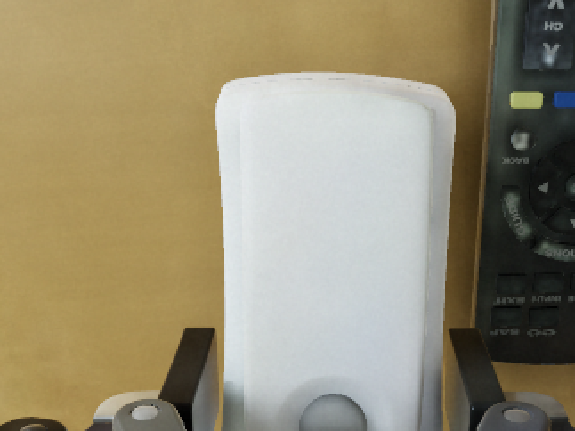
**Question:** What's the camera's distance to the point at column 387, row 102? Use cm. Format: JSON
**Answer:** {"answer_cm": 17.8}

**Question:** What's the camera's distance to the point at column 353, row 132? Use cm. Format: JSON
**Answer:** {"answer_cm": 17.9}

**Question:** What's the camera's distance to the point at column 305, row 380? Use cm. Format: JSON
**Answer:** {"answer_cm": 18.6}

